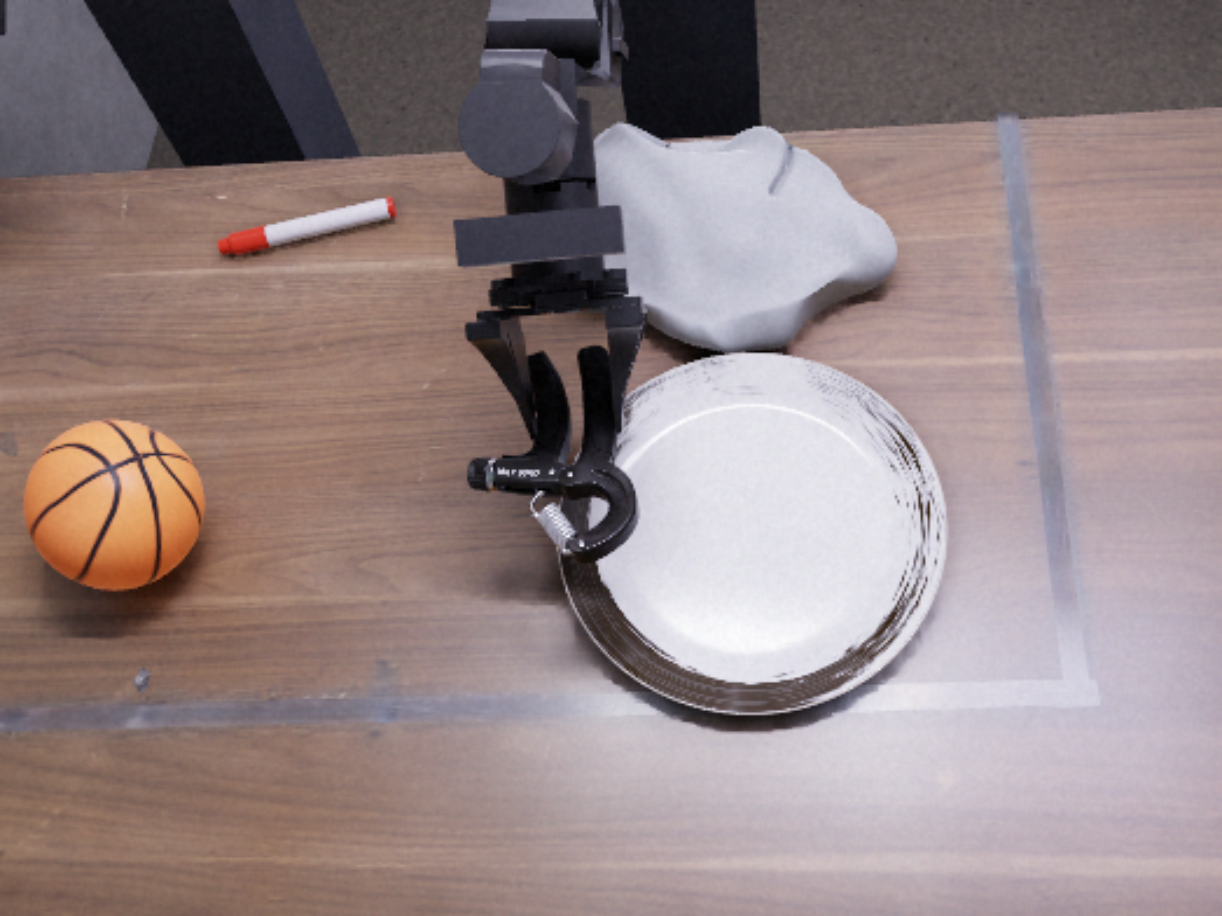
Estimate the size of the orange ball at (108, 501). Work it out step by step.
Actual size ~ 11.7 cm
Edges: (34, 465), (193, 544)
Size in the image = sqrt((193 - 34)**2 + (544 - 465)**2) = 178 px
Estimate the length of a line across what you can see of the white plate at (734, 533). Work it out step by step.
Actual size ~ 25.9 cm
Edges: (684, 705), (838, 371)
Size in the image = sqrt((838 - 684)**2 + (705 - 371)**2) = 368 px
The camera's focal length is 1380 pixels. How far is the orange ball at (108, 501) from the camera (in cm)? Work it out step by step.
Depth = focal length * actual size / size in the image = 1380 * 11.7 / 178 = 90.7 cm
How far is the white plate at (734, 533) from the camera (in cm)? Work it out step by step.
Depth = focal length * actual size / size in the image = 1380 * 25.9 / 368 = 97.1 cm
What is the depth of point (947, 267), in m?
1.026
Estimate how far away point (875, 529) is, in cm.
92.5
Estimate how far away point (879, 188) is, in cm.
107.1
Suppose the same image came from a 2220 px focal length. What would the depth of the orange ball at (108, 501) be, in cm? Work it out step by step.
Depth = focal length * actual size / size in the image = 2220 * 11.7 / 178 = 145.9 cm
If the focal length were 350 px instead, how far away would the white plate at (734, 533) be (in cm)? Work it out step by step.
Depth = focal length * actual size / size in the image = 350 * 25.9 / 368 = 24.6 cm
